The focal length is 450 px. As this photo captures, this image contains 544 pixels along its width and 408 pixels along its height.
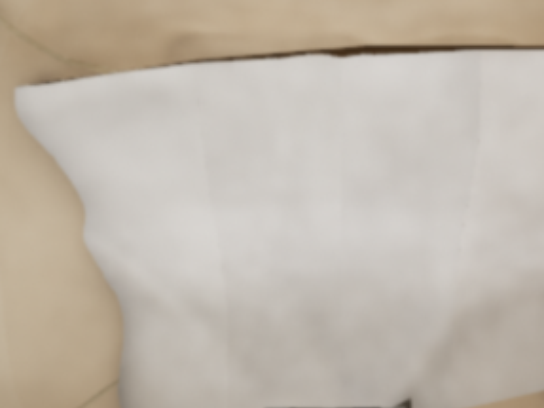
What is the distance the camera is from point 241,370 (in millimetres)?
243

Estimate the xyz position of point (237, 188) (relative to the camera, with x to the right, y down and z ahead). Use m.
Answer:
(-0.012, -0.006, 0.214)

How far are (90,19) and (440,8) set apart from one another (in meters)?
0.16

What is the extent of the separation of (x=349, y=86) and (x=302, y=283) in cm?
10.4

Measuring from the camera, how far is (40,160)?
0.21 meters

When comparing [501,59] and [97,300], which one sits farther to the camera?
[97,300]

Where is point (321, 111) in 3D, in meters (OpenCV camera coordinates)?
(0.025, -0.041, 0.205)

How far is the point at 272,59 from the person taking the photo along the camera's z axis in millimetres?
198

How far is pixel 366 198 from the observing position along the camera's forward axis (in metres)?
0.22

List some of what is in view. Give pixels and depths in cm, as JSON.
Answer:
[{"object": "white sheet", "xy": [357, 283], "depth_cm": 23.7}]

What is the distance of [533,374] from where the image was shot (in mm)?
209

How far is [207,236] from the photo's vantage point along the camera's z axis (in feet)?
0.75

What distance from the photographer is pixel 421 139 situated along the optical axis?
19.9cm

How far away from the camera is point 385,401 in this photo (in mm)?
228

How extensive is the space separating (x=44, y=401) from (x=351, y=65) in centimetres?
19.4

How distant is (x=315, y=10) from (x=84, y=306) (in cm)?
18.1

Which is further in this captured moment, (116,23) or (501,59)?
(116,23)
